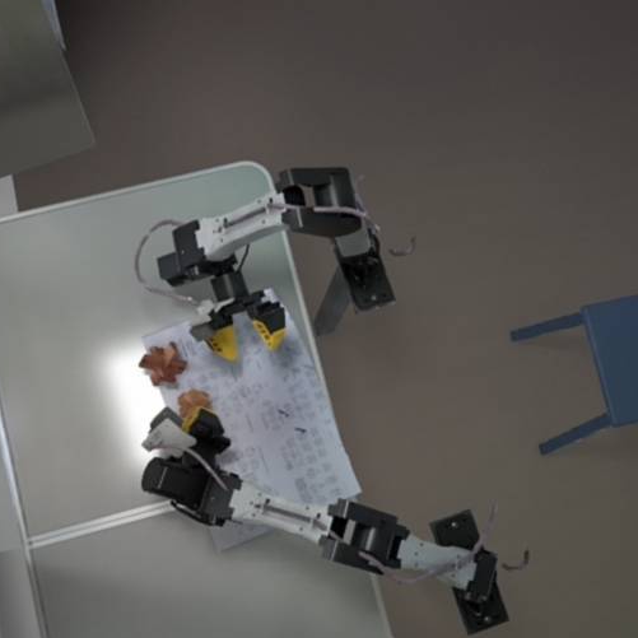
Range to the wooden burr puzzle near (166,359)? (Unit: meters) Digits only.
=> 1.72
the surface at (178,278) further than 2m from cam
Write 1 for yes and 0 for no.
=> 0
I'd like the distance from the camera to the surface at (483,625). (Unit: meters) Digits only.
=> 1.70
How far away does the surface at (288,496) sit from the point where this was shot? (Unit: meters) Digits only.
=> 1.74
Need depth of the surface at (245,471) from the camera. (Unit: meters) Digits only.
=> 1.74
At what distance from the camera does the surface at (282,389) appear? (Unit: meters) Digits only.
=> 1.77
